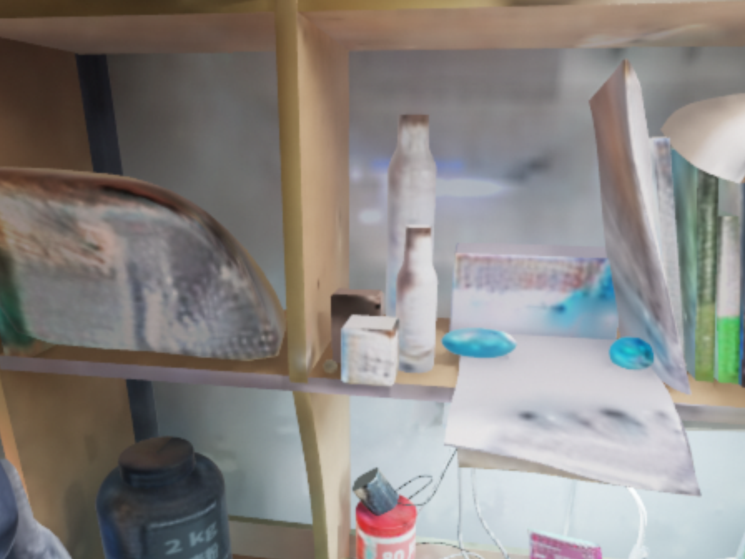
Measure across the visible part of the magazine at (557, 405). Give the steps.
True span ≈ 20.9 cm
Endpoints: (454, 393), (681, 421)
Apparent span = √((681 - 454)² + (421 - 393)²) = 229 px
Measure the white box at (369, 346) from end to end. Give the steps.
True span ≈ 7.2 cm
Endpoints: (368, 384), (371, 316)
Apparent span = √((371 - 368)² + (384 - 316)²) = 68 px
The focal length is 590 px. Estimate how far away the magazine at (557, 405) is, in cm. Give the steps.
Distance from the camera = focal length · true span / apparent span = 590 · 20.9 / 229 = 53.8 cm
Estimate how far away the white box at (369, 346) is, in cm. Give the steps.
Distance from the camera = focal length · true span / apparent span = 590 · 7.2 / 68 = 62.5 cm
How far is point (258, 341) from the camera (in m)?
0.651
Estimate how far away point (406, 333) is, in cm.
64.1
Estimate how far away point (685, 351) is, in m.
0.660
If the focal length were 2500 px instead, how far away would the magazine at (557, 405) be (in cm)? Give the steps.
Distance from the camera = focal length · true span / apparent span = 2500 · 20.9 / 229 = 228.2 cm
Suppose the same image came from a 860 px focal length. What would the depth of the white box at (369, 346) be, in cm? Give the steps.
Distance from the camera = focal length · true span / apparent span = 860 · 7.2 / 68 = 91.1 cm
